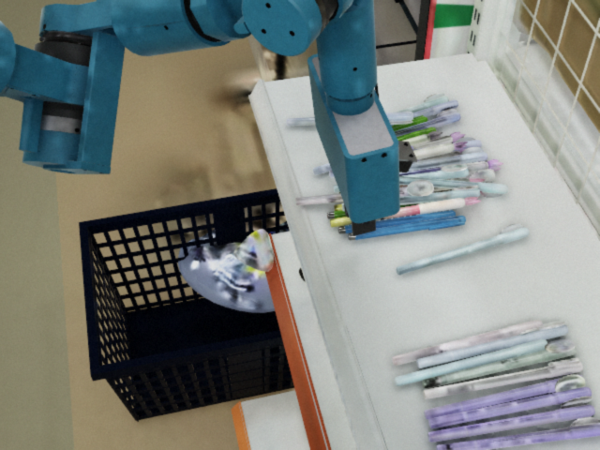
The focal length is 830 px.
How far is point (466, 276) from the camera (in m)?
0.847
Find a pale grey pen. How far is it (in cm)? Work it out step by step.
Location: (553, 369)
Edges: (422, 393), (582, 364)
Size in pixels = sqrt((582 - 422)^2 + (393 - 364)^2) = 163 px
Real size: about 15.1 cm
Depth = focal length * real size / size in pixels = 830 * 15.1 / 163 = 76.9 cm
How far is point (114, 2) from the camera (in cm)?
70.1
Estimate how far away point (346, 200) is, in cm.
73.9
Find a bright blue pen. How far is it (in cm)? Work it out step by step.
Location: (425, 226)
Edges: (347, 237), (465, 219)
Size in pixels = sqrt((465 - 347)^2 + (237 - 219)^2) = 119 px
Real size: about 12.8 cm
Depth = focal length * real size / size in pixels = 830 * 12.8 / 119 = 89.3 cm
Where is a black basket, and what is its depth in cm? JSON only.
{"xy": [195, 356], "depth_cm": 149.8}
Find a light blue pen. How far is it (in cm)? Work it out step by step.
Location: (561, 330)
Edges: (416, 362), (567, 326)
Size in pixels = sqrt((567 - 416)^2 + (362 - 326)^2) = 155 px
Real size: about 15.0 cm
Depth = focal length * real size / size in pixels = 830 * 15.0 / 155 = 80.3 cm
